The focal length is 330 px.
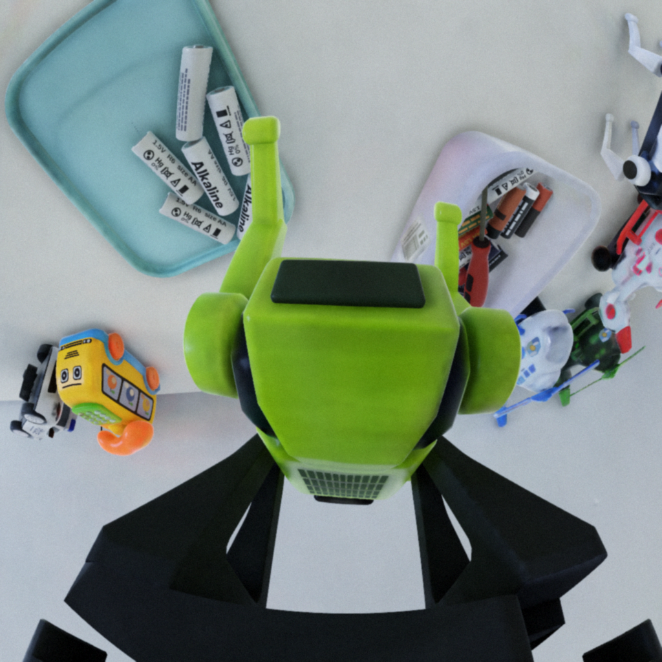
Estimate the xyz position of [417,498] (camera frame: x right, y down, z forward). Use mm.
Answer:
(28, 55, 95)

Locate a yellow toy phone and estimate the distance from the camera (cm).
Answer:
(99,394), 23.0 cm

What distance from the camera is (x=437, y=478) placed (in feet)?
0.254

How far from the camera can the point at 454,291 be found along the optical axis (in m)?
0.097

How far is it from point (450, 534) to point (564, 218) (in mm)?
234

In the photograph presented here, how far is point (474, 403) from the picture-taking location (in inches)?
2.22

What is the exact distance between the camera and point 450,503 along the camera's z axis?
0.218 ft

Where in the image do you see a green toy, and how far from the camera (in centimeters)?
(366, 414), 4.2 centimeters

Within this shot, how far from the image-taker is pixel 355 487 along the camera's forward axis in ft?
0.278

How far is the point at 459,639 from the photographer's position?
0.027 m

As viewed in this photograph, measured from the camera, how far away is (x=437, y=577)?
0.241ft

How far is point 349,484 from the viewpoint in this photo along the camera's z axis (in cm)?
8.2

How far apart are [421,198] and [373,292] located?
0.628 ft

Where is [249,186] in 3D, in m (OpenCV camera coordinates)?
(-0.045, -0.081, 0.168)

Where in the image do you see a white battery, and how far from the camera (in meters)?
(190,85), 0.110 meters

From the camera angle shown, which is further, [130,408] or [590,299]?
[590,299]

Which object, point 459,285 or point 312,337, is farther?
point 459,285

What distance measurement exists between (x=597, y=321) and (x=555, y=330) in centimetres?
13.2

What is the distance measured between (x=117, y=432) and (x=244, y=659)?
32.7 centimetres
